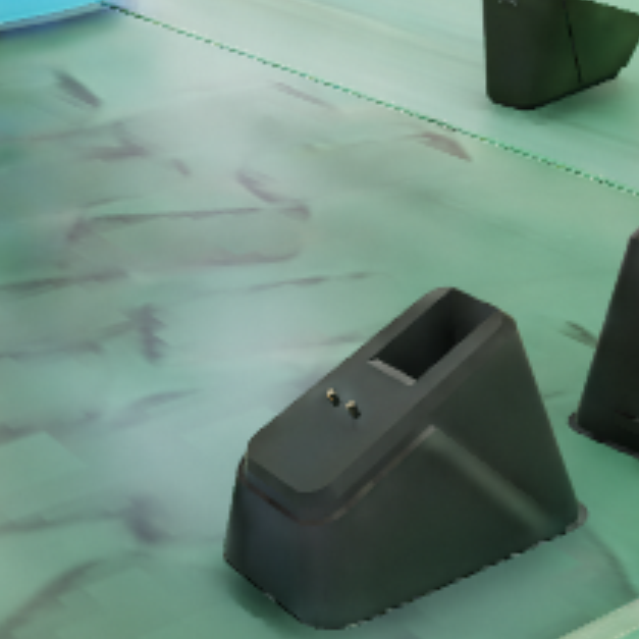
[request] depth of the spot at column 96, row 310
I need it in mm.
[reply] The camera is 441 millimeters from the spot at column 96, row 310.
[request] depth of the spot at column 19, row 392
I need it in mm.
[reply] The camera is 396 millimeters from the spot at column 19, row 392.
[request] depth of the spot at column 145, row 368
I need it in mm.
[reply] The camera is 404 millimeters from the spot at column 145, row 368.
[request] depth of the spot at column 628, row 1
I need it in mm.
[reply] The camera is 799 millimeters from the spot at column 628, row 1.
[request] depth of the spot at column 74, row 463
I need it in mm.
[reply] The camera is 360 millimeters from the spot at column 74, row 463.
